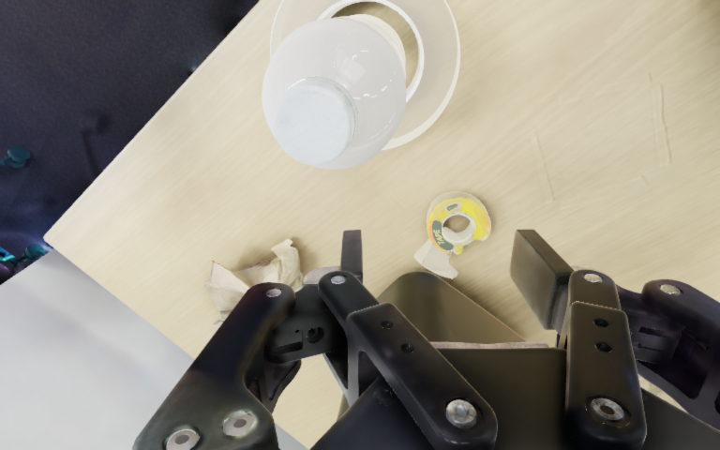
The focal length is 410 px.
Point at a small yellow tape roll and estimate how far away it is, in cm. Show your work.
Pixel: (483, 227)
Edges: (422, 265), (477, 198)
Apparent size = sqrt((477 - 422)**2 + (265 - 198)**2) = 87 px
Actual size ~ 7.6 cm
Depth = focal length * actual size / apparent size = 410 * 7.6 / 87 = 35.8 cm
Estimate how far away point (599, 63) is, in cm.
29.2
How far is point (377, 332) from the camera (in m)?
0.091
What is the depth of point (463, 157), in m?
0.333
